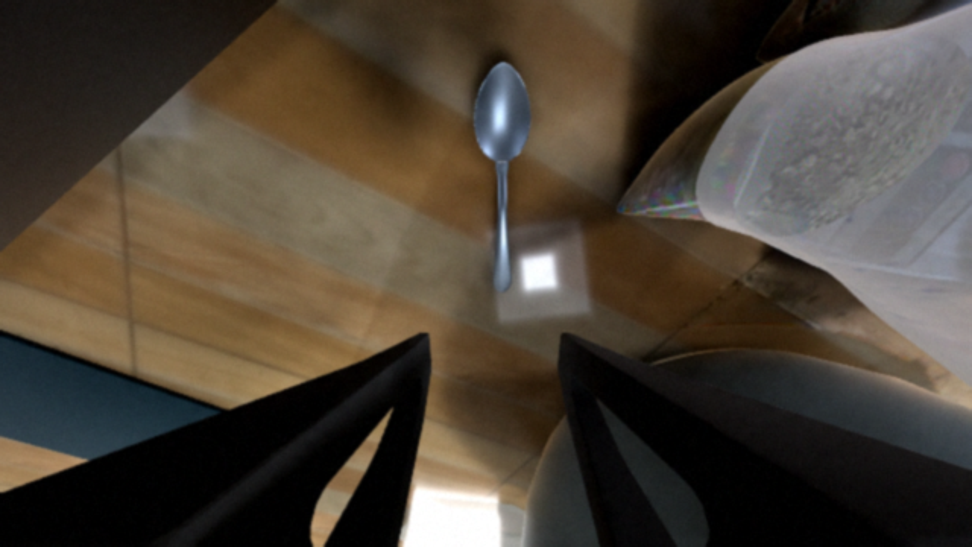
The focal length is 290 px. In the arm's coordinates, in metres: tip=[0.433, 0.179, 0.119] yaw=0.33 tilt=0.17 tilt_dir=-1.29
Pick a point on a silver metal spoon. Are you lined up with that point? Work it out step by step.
Silver metal spoon: at (500, 135)
Where the gripper would land: (491, 226)
Error right in the picture ≈ 0.005 m
Error up in the picture ≈ 0.054 m
Picture right, in the arm's axes = (cos(yaw), sin(yaw)) = (cos(0.33), sin(0.33)) = (0.946, 0.324)
Picture up, in the arm's axes = (-sin(yaw), cos(yaw)) = (-0.324, 0.946)
Move = error right · picture right + error up · picture up = 0.005 · (0.946, 0.324) + 0.054 · (-0.324, 0.946) = (-0.013, 0.053) m
New position = tip + move = (0.433, 0.179) + (-0.013, 0.053) = (0.420, 0.232) m
Length of the move = √((-0.013)² + 0.053²) = 0.055 m
Lined up (within 0.02 m)? 0.055 ≥ 0.02, so no
